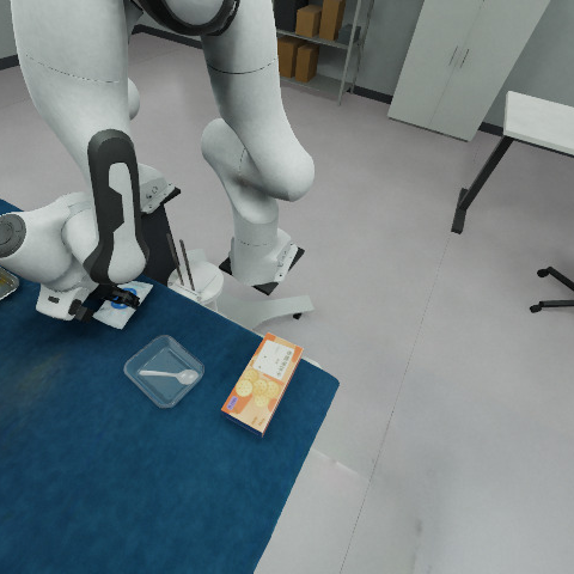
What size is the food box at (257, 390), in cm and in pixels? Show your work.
Physical span ~ 20.3 cm
Opposite edges: (240, 426), (283, 338)
Span in the image = sqrt((283 - 240)**2 + (426 - 338)**2) = 98 px
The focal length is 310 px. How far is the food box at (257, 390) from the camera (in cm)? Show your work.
Distance = focal length * physical span / span in the image = 310 * 20.3 / 98 = 64.2 cm
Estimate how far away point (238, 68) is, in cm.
43.6
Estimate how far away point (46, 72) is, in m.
0.336
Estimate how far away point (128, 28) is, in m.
0.362
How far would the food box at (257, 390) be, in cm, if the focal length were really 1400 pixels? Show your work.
Distance = focal length * physical span / span in the image = 1400 * 20.3 / 98 = 290.0 cm
